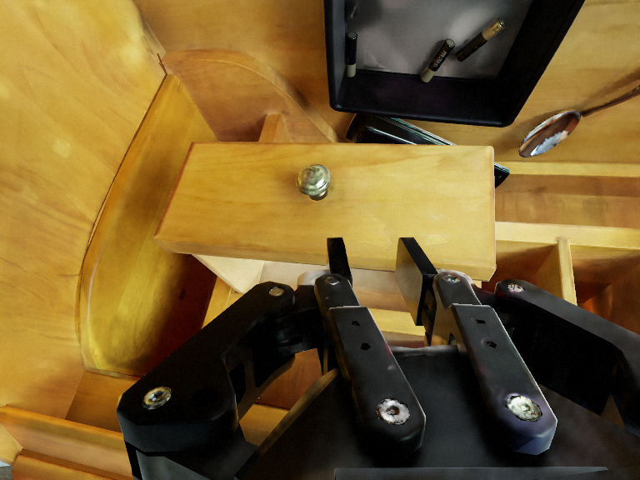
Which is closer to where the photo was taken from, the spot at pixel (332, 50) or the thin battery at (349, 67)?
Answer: the spot at pixel (332, 50)
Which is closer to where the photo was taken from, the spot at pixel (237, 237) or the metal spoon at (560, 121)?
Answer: the spot at pixel (237, 237)
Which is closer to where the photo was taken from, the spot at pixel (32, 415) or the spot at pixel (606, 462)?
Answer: the spot at pixel (606, 462)
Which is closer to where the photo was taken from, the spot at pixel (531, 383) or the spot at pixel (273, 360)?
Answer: the spot at pixel (531, 383)
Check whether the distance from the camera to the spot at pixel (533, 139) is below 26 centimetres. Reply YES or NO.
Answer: NO
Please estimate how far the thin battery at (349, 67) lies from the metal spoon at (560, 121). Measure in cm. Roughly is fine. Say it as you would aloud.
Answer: twenty-three centimetres
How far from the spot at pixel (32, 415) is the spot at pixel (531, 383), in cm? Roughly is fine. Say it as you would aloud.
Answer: thirty-two centimetres
